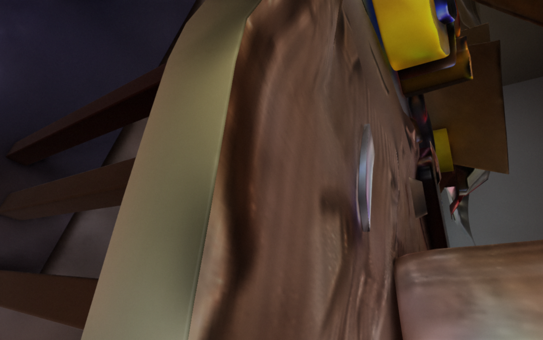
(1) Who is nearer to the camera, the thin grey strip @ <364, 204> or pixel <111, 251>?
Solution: Going with pixel <111, 251>.
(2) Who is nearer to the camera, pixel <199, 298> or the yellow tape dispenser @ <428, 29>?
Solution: Going with pixel <199, 298>.
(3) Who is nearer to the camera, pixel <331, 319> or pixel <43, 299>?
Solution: Going with pixel <331, 319>.
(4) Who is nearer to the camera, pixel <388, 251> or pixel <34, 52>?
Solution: Going with pixel <388, 251>.
